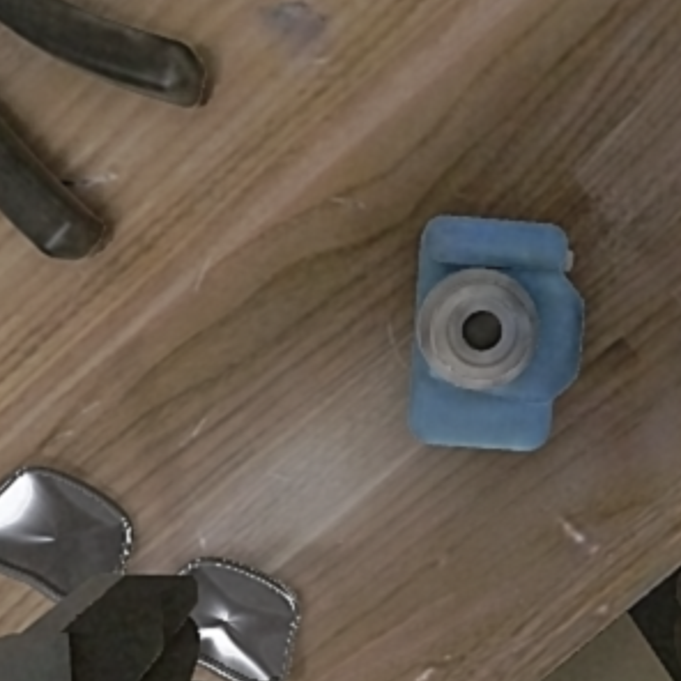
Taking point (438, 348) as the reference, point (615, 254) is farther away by 1 inch.
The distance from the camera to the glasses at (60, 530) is 9 inches.
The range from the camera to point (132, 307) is 9 inches.
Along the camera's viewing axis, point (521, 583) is 8 inches out.
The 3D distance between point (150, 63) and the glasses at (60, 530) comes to 7 inches.
